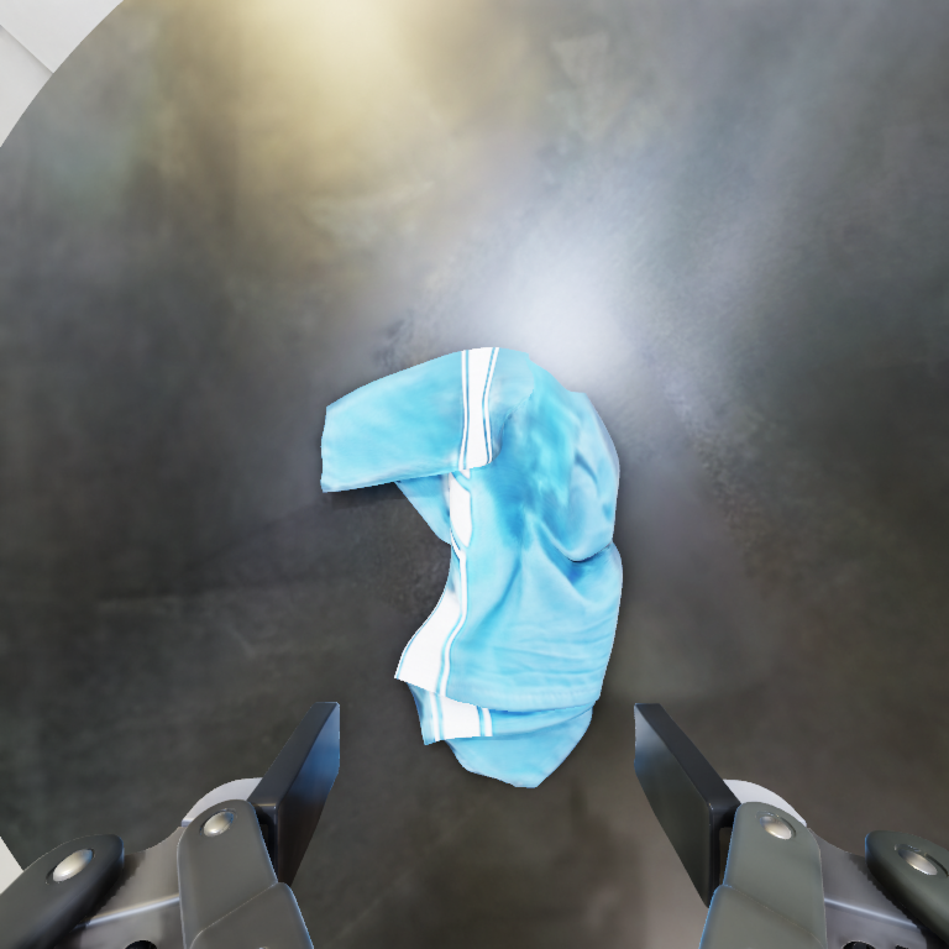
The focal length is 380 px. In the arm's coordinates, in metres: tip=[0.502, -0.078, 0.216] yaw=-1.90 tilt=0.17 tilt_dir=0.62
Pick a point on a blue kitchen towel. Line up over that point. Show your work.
Blue kitchen towel: pixel (522, 681)
Where the gripper would land: (507, 612)
Gap right in the picture ~ 0.009 m
Gap up in the picture ~ -0.045 m
Picture right, in the arm's axes = (cos(yaw), sin(yaw)) = (cos(-1.90), sin(-1.90)) = (-0.323, -0.946)
Picture up, in the arm's axes = (-sin(yaw), cos(yaw)) = (0.946, -0.323)
Move = gap right * picture right + gap up * picture up = 0.009 * (-0.323, -0.946) + (-0.045) * (0.946, -0.323) = (-0.045, 0.006) m
New position = tip + move = (0.502, -0.078) + (-0.045, 0.006) = (0.457, -0.072) m
Distance to move = sqrt((-0.045)**2 + 0.006**2) = 0.045 m
Lined up to begin with (within 0.02 m)? 0.045 >= 0.02, so no
